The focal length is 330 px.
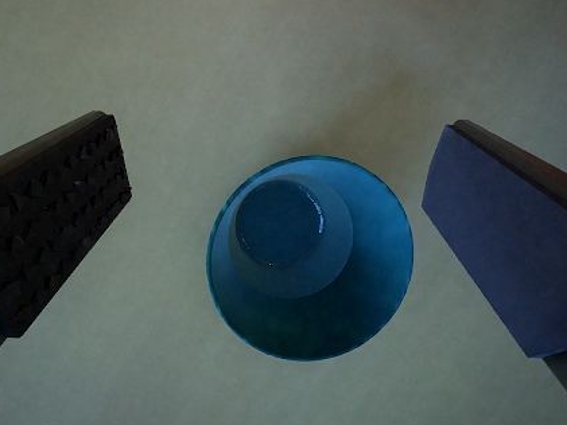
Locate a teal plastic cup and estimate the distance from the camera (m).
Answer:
(336, 223), 0.161 m

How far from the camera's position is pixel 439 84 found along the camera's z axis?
20.1 centimetres

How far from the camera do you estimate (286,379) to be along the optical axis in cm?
21.3

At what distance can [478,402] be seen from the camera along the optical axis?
241 millimetres

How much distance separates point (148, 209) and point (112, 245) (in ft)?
0.096

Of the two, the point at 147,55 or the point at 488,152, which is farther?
the point at 147,55

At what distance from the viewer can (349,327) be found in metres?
0.135

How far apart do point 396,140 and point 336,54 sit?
0.062 metres

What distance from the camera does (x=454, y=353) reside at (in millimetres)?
231

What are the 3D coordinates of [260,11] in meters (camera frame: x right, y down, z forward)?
(-0.013, -0.111, 0.177)

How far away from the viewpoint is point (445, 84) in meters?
0.202

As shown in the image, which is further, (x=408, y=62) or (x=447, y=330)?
(x=447, y=330)

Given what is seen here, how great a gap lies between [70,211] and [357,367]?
0.676ft

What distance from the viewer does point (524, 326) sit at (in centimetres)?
5.7

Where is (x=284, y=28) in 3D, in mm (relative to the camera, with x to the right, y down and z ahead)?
(0, -103, 181)

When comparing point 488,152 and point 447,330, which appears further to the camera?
point 447,330

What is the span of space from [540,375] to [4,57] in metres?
0.388

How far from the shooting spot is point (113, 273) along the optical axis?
0.184 m
